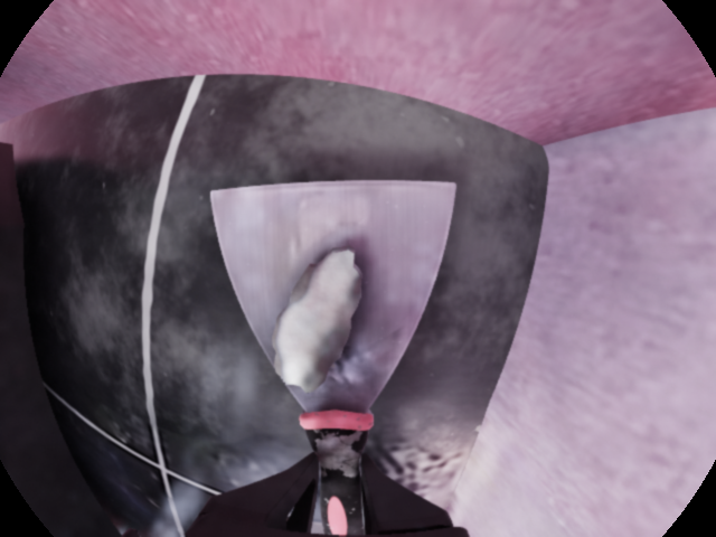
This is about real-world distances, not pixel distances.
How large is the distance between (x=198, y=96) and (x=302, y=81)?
0.205 ft

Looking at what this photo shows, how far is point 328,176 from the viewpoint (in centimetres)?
13.1

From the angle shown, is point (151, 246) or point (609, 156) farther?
point (151, 246)

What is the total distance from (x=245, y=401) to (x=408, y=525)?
12.9cm

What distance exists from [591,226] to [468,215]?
0.066m

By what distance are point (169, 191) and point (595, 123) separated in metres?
0.222

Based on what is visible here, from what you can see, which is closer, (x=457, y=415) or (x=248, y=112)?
(x=248, y=112)

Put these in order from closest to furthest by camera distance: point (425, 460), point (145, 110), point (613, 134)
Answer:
point (613, 134), point (145, 110), point (425, 460)

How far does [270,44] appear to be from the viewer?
92 mm

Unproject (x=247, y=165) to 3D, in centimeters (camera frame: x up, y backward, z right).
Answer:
(5.3, -12.9, -5.6)

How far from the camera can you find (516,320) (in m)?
0.144

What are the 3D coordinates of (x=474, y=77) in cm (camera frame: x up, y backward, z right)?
(8.1, -9.3, 5.0)

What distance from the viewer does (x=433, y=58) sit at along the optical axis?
0.289ft

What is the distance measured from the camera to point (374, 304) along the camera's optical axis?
102 mm

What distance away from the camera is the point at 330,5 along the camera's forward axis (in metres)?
0.066

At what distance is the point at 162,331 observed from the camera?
14.0cm

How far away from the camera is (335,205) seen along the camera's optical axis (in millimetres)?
97
